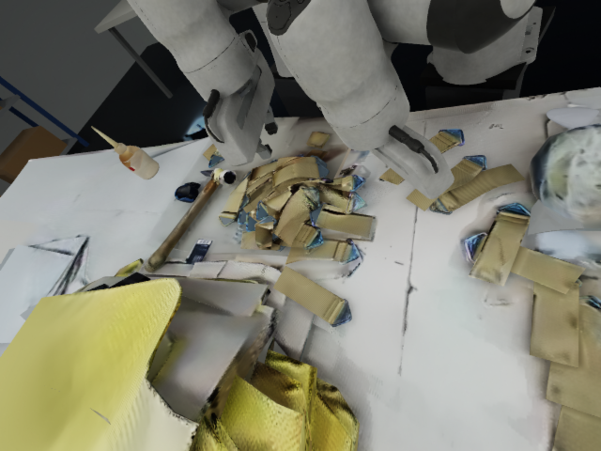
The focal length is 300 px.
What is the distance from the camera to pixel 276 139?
70.2cm

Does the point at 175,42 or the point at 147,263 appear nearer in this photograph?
the point at 175,42

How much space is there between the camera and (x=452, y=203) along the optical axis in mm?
454

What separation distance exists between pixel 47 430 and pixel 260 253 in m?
0.36

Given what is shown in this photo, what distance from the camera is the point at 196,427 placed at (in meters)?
0.27

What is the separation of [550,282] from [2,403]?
0.75 meters

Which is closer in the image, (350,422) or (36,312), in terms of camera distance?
(350,422)

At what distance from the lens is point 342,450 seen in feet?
1.09

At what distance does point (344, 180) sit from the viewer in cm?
53.3

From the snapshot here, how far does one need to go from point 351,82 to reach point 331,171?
1.030 ft

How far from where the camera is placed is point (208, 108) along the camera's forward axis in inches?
14.64

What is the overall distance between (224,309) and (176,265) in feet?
0.75

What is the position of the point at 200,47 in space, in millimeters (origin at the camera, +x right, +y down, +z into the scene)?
(-119, -211, 353)

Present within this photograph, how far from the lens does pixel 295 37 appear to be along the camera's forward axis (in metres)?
0.24

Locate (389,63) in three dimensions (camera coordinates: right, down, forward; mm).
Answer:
(90, -165, 304)

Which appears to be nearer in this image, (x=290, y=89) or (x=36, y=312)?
(x=36, y=312)

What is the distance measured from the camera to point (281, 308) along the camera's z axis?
18.04 inches
